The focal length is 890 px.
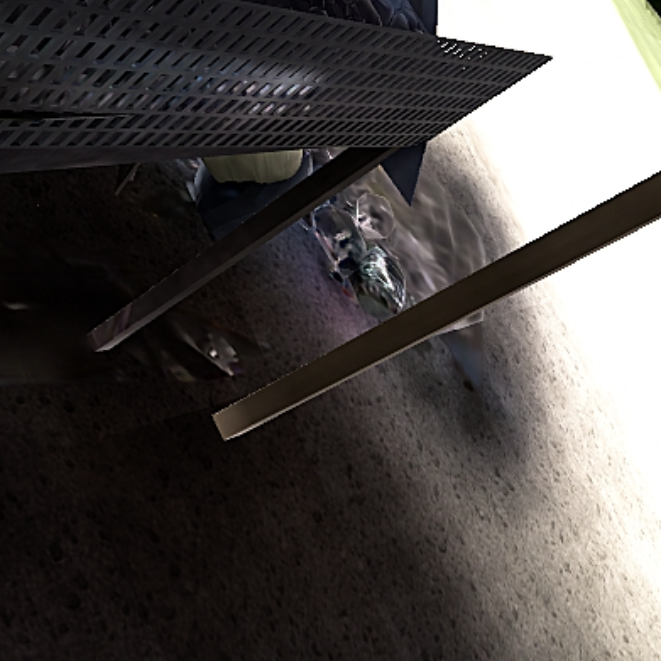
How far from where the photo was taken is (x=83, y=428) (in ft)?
5.273

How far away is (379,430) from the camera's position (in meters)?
2.270

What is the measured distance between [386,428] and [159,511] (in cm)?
80.3

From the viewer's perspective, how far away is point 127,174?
5.456 ft

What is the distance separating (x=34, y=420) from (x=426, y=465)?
3.779ft

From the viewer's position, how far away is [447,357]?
2.710m

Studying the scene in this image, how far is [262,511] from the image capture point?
1.886 meters

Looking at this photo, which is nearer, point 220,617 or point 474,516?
point 220,617

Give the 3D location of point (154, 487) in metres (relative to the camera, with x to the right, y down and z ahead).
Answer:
(-0.333, 0.297, 1.665)

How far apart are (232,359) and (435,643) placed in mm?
821

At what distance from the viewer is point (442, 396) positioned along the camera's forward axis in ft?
8.419

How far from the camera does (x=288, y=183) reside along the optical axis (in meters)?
2.036

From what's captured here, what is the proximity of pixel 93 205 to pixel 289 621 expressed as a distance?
0.975 meters

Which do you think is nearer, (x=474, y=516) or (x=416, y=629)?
(x=416, y=629)

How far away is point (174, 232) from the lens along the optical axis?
2077 millimetres

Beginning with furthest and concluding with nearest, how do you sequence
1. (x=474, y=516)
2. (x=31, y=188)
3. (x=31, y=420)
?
(x=474, y=516)
(x=31, y=188)
(x=31, y=420)

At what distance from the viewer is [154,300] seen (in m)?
1.624

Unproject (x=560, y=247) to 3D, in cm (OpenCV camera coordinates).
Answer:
(37.0, -13.3, 144.6)

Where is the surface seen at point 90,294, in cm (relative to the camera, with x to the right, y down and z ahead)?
(-49.0, -7.2, 179.7)

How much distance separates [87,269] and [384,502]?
90.7 cm

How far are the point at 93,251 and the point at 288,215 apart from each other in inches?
24.02

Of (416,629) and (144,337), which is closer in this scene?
(144,337)

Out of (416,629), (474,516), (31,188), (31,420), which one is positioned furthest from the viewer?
(474,516)
